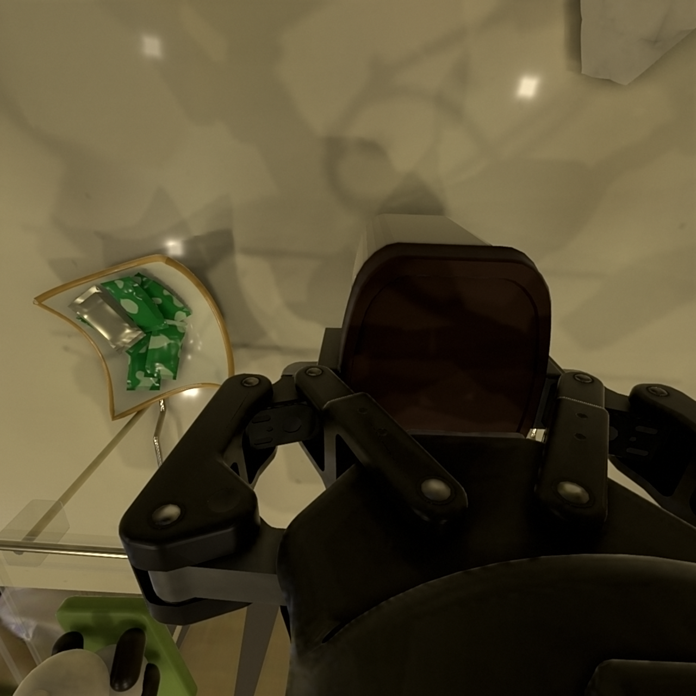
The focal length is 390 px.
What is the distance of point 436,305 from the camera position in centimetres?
11.8

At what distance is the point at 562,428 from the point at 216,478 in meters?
0.077

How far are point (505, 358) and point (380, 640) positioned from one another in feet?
0.332

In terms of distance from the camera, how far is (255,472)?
0.372ft

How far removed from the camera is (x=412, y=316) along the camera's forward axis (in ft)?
0.394

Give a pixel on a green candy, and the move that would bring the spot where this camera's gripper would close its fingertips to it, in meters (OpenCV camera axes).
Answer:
[149,319], offset (-0.150, -0.015, 0.060)

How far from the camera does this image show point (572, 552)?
6.8 centimetres

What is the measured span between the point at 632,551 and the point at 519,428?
0.226ft

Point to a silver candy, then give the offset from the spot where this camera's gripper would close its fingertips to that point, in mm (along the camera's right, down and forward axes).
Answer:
(86, 306), offset (-182, -22, 51)

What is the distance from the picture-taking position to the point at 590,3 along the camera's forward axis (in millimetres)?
174

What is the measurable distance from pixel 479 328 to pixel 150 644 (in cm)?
19.2

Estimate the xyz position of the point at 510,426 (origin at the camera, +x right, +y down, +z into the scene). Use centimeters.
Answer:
(5.7, 2.7, 13.7)

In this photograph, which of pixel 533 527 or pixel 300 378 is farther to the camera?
pixel 300 378

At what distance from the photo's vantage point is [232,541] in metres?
0.072

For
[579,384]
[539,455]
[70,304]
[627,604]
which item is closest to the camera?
[627,604]

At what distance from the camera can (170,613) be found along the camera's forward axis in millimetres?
76

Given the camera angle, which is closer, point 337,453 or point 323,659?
point 323,659

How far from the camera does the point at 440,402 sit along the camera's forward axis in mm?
133

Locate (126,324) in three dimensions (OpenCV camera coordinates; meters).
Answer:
(-0.131, -0.014, 0.230)
